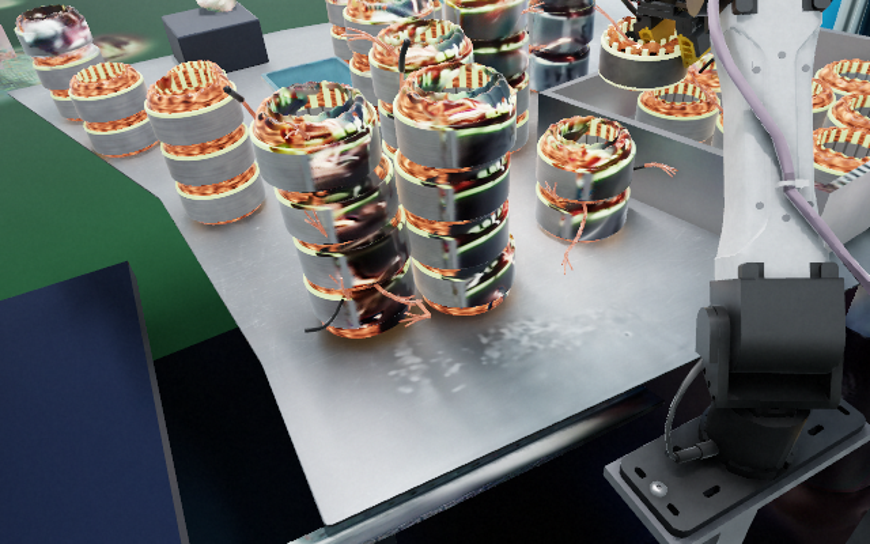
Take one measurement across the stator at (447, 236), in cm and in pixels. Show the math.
True size ≈ 10.3 cm
Edges: (409, 239), (509, 232)
Apparent size = √((509 − 409)² + (239 − 232)²) = 100 px
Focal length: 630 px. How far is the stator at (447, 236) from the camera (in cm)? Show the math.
Depth = focal length × true size / apparent size = 630 × 10.3 / 100 = 64.9 cm
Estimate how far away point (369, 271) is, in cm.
58.9
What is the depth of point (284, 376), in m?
0.627
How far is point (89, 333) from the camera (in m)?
1.391
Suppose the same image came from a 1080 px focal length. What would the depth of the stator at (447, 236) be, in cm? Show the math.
Depth = focal length × true size / apparent size = 1080 × 10.3 / 100 = 111.2 cm
